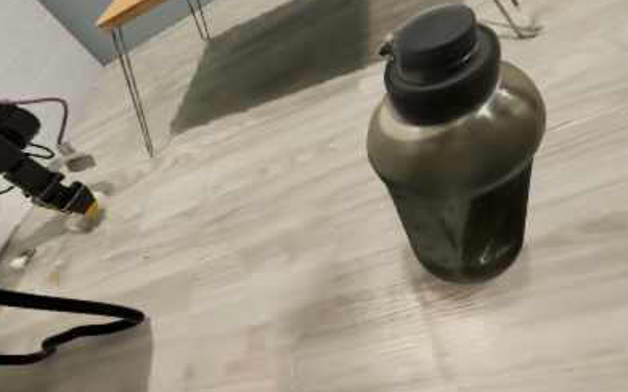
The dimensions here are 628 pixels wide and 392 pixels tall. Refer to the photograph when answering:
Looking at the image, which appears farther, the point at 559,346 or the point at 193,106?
the point at 193,106

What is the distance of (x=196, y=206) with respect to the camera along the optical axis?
59.8 centimetres

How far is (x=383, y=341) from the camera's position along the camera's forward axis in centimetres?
32.7

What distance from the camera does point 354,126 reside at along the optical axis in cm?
55.2

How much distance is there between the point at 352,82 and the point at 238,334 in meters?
0.455

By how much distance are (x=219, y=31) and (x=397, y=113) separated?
3.327 feet

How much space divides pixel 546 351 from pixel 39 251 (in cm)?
92.1

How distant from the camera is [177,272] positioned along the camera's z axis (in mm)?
516

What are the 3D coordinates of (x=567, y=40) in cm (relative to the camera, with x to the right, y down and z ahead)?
(33.1, -19.7, 47.4)

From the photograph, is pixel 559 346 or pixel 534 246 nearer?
pixel 559 346

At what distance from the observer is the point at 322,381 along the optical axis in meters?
0.327

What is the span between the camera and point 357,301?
1.200 ft

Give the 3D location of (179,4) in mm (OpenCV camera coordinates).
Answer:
(-470, -651, 1285)

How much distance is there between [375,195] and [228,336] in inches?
10.08

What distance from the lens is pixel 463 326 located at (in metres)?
0.306

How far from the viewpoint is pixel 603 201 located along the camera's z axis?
1.073 ft

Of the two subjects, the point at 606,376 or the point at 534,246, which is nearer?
the point at 606,376
